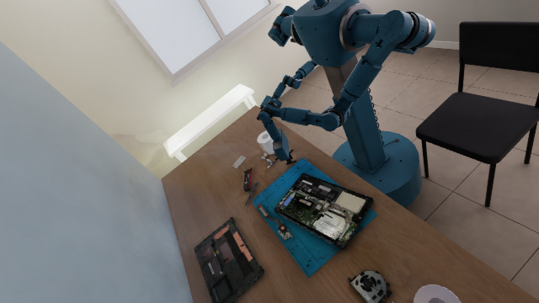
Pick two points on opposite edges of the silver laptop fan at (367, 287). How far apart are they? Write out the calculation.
Actual span: about 9.1 cm
Edge pixels: (359, 295), (381, 276)
Span in the image = sqrt((381 - 359)^2 + (295 - 276)^2) = 29 px
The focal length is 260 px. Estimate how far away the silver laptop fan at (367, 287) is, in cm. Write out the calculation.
Distance from the camera = focal length * actual span / span in the image = 260 * 9.1 / 29 = 81.6 cm
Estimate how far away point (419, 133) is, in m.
1.501
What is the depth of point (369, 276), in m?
0.849
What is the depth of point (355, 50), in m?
1.078
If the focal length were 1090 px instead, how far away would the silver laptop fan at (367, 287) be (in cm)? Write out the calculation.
Distance from the camera = focal length * actual span / span in the image = 1090 * 9.1 / 29 = 342.0 cm
